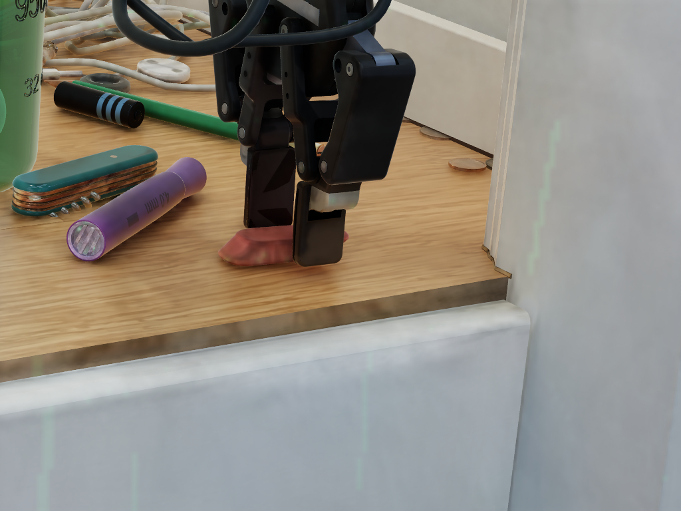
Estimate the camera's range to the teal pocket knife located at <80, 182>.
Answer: 108.4 cm
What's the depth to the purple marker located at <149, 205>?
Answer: 105.6 cm
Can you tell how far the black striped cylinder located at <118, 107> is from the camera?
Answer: 121.1 cm
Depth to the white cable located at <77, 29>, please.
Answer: 128.1 cm
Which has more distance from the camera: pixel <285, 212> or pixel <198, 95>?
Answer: Pixel <198, 95>
